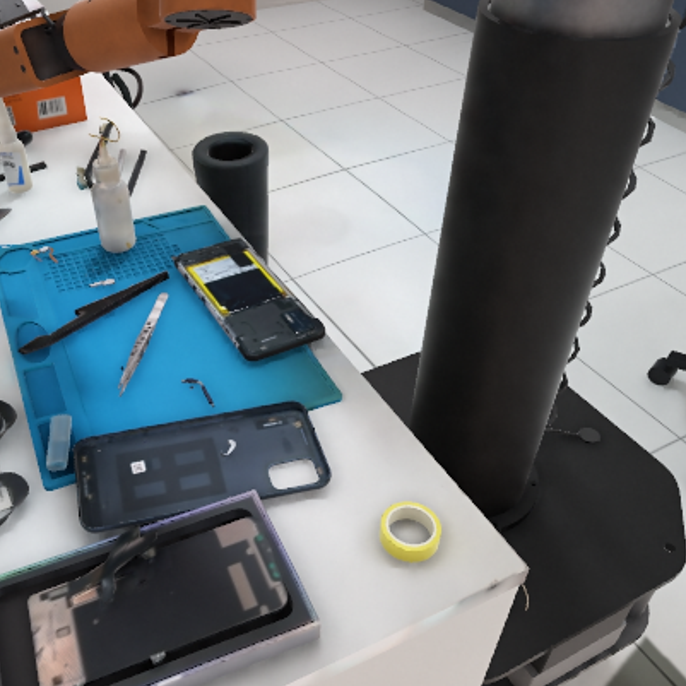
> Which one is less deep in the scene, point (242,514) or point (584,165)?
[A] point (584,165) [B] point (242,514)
B
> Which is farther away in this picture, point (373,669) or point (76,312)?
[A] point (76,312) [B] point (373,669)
A
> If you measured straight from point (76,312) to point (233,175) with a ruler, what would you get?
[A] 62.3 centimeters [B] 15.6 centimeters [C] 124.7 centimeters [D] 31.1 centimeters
C
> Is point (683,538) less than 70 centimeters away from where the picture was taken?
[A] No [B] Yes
A
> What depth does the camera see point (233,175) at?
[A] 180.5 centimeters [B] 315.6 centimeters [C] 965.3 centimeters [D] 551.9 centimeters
A
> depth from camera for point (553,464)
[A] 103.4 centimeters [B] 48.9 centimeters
A
